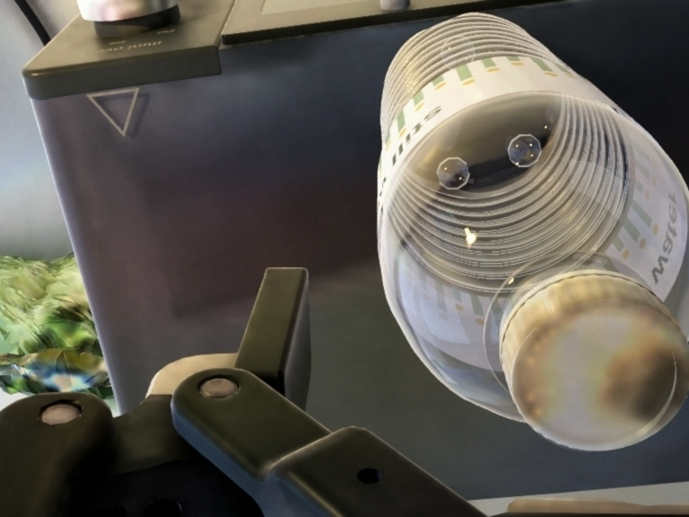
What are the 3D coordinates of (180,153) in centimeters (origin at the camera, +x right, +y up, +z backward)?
(-6.0, 3.8, -32.9)

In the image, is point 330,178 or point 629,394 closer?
point 629,394

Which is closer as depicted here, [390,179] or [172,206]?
[390,179]

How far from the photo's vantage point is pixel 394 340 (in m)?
0.36

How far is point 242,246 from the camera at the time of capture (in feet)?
1.12

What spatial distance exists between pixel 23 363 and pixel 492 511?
34.3cm

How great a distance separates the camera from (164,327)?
355mm

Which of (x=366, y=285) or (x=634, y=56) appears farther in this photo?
(x=366, y=285)

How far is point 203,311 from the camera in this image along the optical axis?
0.35 m

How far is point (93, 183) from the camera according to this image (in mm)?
334

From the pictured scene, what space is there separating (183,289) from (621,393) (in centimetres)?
23.8

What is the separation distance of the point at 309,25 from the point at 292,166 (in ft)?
0.17

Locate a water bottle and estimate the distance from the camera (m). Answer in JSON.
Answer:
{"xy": [475, 150], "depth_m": 0.161}

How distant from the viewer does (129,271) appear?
34.7 centimetres

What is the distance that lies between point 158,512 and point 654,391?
74 millimetres

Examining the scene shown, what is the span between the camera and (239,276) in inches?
13.66

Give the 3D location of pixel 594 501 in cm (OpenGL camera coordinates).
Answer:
(2.7, -2.7, -9.8)

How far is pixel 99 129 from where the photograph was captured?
32.6 centimetres
